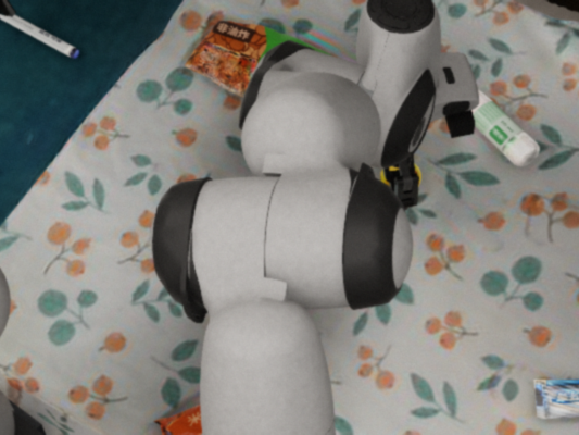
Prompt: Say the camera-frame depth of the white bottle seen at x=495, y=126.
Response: 7.4 feet

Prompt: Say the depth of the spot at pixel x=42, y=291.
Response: 7.3 feet

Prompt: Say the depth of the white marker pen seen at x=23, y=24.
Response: 7.8 feet

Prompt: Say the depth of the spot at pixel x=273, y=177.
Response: 5.3 feet

